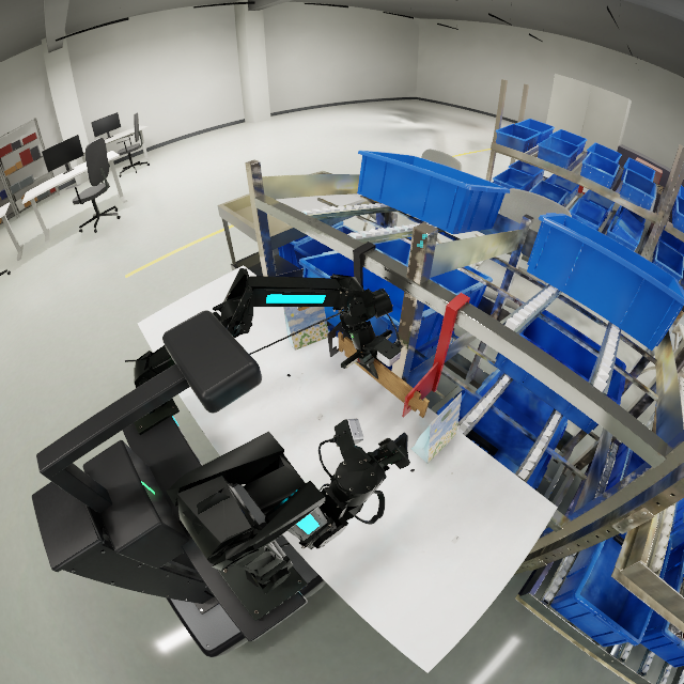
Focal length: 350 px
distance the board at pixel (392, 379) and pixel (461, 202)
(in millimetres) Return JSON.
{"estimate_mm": 581}
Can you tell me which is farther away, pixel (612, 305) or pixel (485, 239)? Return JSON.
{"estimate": "pixel (485, 239)"}
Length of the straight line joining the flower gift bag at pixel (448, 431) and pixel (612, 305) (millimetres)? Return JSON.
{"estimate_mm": 563}
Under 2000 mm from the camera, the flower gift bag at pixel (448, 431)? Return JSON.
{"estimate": true}
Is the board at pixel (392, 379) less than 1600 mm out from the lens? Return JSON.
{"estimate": true}
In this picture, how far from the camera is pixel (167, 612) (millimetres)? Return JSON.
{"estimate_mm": 1050}
